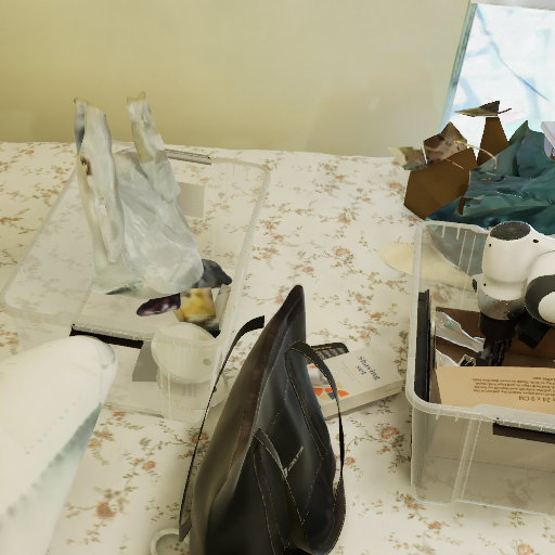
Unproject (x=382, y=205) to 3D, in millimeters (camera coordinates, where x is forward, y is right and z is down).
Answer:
(2198, 267, -184)

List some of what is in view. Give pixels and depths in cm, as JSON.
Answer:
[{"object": "black tote bag", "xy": [245, 472], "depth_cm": 120.6}, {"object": "translucent plastic bag", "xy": [123, 240], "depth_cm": 161.9}]

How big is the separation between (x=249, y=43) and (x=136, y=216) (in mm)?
931

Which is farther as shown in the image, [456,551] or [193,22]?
[193,22]

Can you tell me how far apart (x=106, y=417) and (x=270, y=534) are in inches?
17.91

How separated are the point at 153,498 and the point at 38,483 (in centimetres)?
28.7

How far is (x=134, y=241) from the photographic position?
167.2 centimetres

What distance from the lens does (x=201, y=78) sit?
8.173ft

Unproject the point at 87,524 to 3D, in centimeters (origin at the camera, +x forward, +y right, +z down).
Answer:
(140.8, -31.1, 40.3)

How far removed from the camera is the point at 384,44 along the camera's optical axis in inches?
95.80

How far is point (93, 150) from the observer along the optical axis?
1585 mm

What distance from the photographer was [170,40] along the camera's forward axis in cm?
242.0

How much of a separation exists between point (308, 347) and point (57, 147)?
125.1 cm

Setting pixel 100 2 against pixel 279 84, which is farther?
pixel 279 84

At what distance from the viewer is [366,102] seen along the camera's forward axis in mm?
2542

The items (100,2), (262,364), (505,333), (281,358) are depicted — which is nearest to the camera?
(262,364)

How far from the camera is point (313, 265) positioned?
6.568 ft

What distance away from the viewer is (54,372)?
1.336 m
